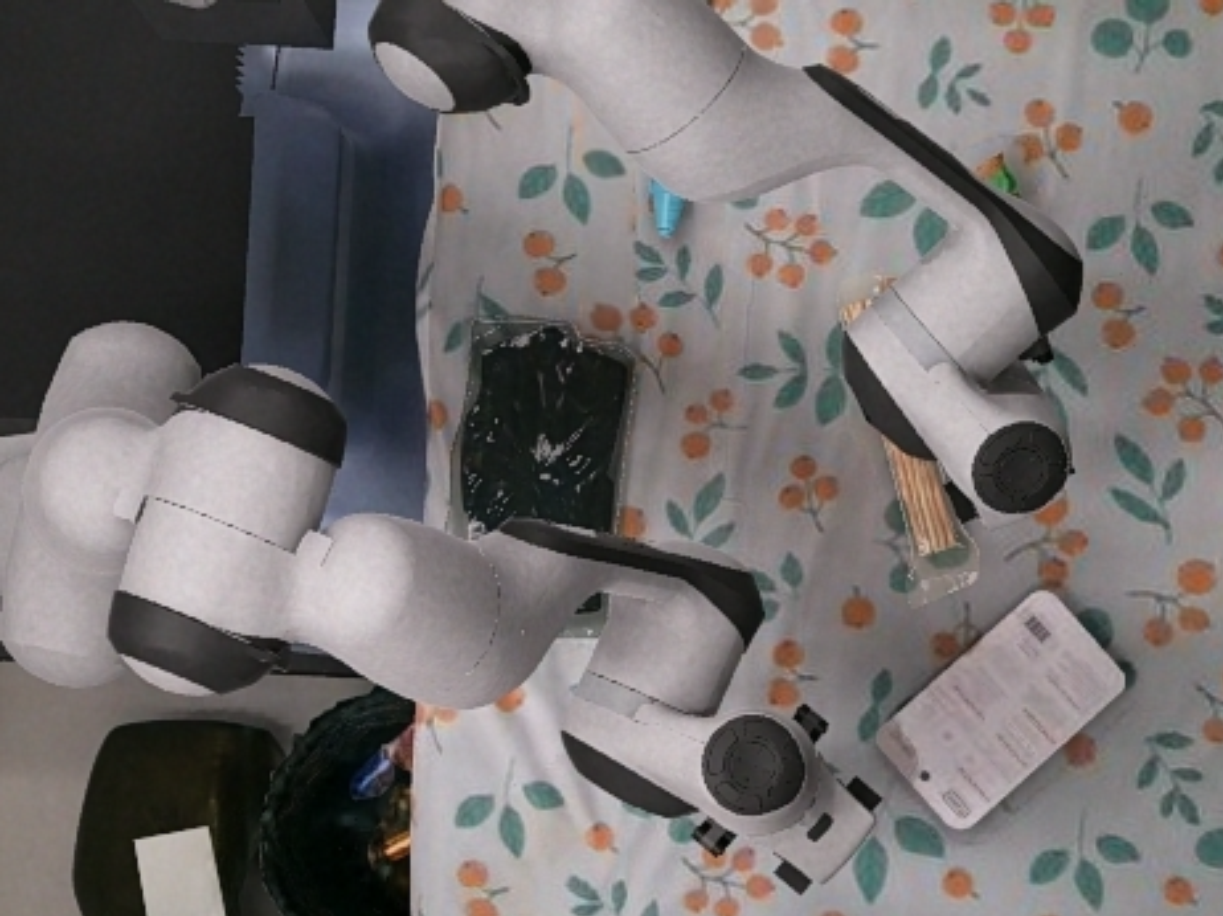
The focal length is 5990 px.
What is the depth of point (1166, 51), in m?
4.547
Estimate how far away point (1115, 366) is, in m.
4.527
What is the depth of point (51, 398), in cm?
414.0
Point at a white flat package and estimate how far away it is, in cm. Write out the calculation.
Location: (970, 747)
Endpoints: (913, 788), (1088, 632)
Size in the image = sqrt((1088 - 913)**2 + (788 - 632)**2) = 234 px
Actual size ~ 17.6 cm
Distance from the camera = focal length * actual size / size in the image = 5990 * 17.6 / 234 = 450.5 cm
